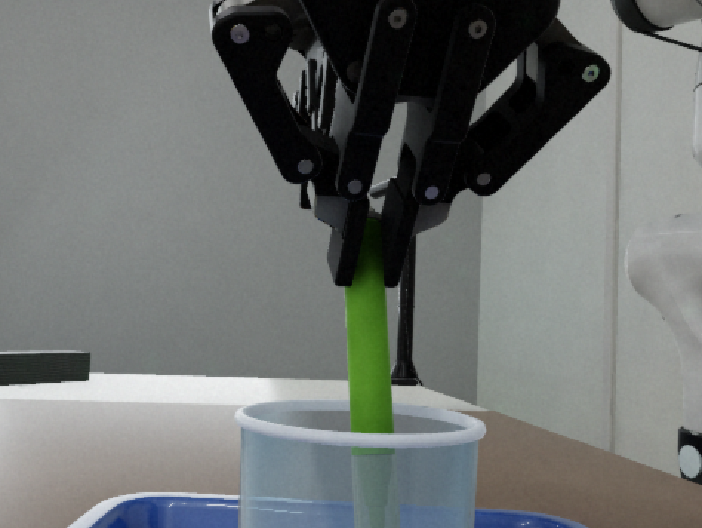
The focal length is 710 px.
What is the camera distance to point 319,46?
0.518 meters

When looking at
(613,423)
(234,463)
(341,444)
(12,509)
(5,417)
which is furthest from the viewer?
(613,423)

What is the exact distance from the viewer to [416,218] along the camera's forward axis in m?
0.261

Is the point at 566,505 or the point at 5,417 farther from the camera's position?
the point at 5,417

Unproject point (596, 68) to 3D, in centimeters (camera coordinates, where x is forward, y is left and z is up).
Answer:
(23.7, -7.9, 6.3)

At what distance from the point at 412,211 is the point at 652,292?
0.678m

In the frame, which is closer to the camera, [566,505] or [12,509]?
[12,509]

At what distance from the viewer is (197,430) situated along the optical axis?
2.577 feet

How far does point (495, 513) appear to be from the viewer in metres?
0.395

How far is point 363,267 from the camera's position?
269 mm

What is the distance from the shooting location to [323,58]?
1.594 feet

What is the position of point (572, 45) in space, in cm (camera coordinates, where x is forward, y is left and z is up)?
(23.6, -7.2, 7.1)

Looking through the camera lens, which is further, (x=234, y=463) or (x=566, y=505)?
(x=234, y=463)

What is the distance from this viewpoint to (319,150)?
0.780ft

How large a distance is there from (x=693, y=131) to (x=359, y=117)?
737 mm

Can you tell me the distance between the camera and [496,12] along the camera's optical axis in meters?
0.221

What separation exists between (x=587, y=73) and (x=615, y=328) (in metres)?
1.835

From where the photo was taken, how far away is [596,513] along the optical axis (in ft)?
1.700

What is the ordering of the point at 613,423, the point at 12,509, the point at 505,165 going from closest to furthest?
1. the point at 505,165
2. the point at 12,509
3. the point at 613,423

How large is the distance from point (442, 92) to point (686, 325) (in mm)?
679

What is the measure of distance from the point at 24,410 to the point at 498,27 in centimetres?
83.7

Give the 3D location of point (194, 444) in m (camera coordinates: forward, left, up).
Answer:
(0.705, 0.158, -0.181)

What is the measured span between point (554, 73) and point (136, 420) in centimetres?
72.8
